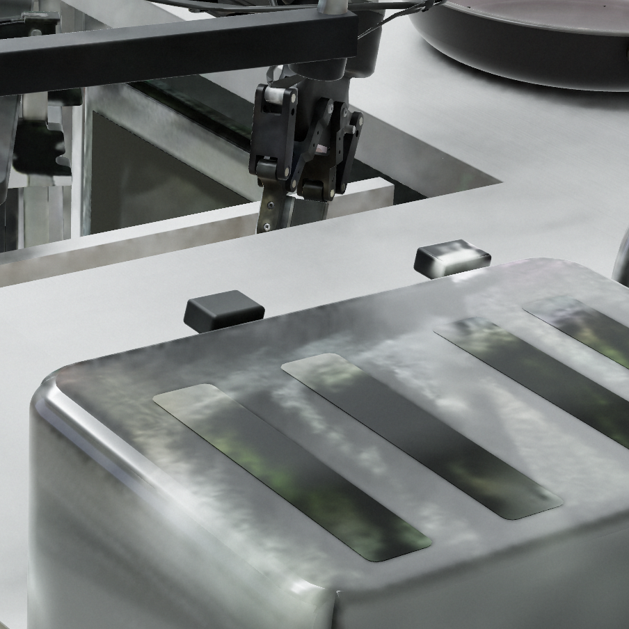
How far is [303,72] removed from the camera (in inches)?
45.21

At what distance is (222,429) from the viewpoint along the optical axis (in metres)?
0.84

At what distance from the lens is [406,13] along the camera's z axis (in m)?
1.45

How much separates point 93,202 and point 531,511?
1399 millimetres

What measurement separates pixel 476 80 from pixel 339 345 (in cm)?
90.3

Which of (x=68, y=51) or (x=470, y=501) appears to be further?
(x=68, y=51)

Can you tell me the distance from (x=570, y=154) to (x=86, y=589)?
86.2 centimetres

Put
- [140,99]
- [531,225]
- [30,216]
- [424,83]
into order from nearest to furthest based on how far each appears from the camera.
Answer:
[531,225], [30,216], [424,83], [140,99]

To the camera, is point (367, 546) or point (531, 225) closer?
point (367, 546)

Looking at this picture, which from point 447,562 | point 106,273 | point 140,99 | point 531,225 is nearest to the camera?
point 447,562

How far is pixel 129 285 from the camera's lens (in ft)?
4.59

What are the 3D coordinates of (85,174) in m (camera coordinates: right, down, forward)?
(-0.209, -0.128, 2.163)

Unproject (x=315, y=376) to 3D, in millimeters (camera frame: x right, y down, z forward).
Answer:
(0, 23, 885)

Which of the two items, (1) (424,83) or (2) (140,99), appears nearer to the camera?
(1) (424,83)

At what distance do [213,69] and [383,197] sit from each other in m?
0.58

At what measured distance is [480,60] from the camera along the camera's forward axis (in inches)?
69.97

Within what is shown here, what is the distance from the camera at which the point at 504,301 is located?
960 millimetres

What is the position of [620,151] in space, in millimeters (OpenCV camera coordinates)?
(215, -114, 1661)

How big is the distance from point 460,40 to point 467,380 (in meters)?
0.92

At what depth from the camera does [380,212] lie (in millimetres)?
1528

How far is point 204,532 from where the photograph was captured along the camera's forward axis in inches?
30.78

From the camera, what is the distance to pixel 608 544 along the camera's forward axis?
79.2cm

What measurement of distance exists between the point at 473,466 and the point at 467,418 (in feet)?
0.12
